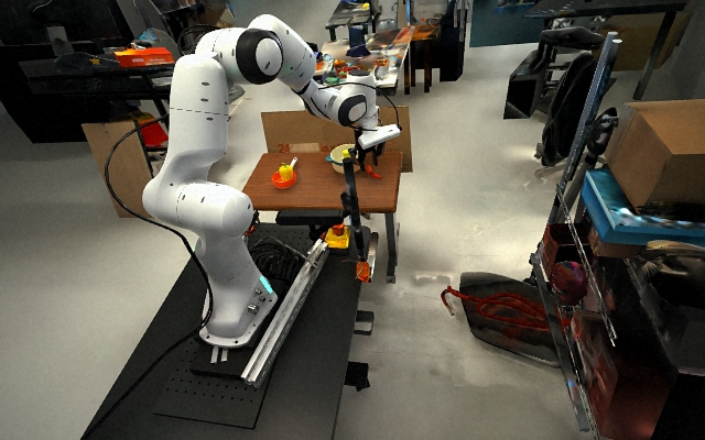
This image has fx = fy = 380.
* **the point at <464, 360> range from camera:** 1.47m
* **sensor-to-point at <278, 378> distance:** 0.92m
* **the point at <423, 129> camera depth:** 2.69m
